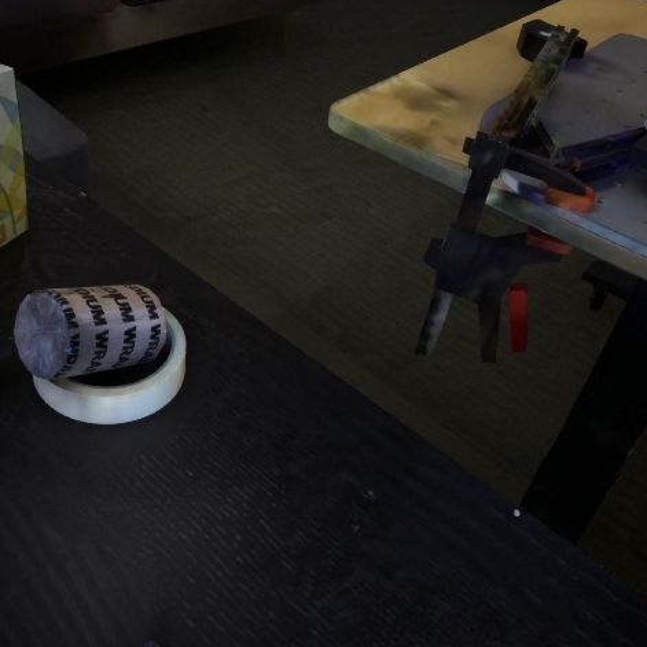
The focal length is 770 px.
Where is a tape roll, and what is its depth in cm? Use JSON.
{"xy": [151, 396], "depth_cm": 45.2}
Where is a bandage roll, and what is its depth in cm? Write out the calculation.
Pixel: (92, 320)
Edge pixels: (15, 339), (164, 317)
Size in pixels = sqrt((164 - 15)^2 + (339 - 317)^2) = 151 px
True size ≈ 8.8 cm
Depth = focal length * true size / size in pixels = 770 * 8.8 / 151 = 44.9 cm
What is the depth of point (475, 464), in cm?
141.2
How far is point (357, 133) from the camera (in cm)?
73.2
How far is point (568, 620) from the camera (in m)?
0.39
